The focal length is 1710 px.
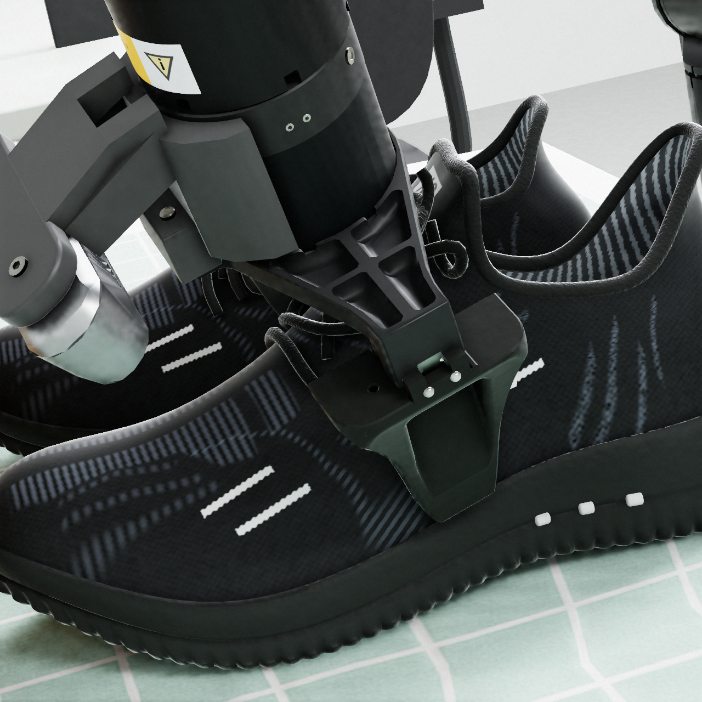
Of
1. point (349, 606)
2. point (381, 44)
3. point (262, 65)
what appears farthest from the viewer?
point (381, 44)

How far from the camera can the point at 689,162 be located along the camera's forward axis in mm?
541

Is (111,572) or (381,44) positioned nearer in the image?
(111,572)

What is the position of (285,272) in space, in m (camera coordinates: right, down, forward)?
(-0.017, -0.020, 0.448)

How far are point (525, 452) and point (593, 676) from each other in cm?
7.9

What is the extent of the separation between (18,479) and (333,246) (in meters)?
0.136

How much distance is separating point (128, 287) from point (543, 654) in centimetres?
49.6

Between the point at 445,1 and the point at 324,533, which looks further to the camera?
the point at 445,1

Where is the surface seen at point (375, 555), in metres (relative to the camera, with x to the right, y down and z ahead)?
(0.007, 0.060, 0.504)

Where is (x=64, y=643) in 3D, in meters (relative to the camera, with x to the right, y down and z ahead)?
(-0.090, 0.092, 0.540)

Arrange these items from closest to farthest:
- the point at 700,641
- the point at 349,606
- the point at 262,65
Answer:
1. the point at 262,65
2. the point at 700,641
3. the point at 349,606

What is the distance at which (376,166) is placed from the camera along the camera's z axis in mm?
454

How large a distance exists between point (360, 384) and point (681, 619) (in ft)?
0.396

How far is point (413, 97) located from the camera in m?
2.130

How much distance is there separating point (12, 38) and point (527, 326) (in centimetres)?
178.5

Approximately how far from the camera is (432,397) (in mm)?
435

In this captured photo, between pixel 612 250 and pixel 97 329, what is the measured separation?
0.226 metres

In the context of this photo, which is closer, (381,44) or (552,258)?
(552,258)

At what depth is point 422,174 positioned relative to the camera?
1.633 ft

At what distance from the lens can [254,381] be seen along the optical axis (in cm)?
51.9

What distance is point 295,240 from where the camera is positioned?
1.460 feet

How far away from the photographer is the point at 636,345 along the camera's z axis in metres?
0.520

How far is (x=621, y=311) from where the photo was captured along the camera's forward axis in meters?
0.518
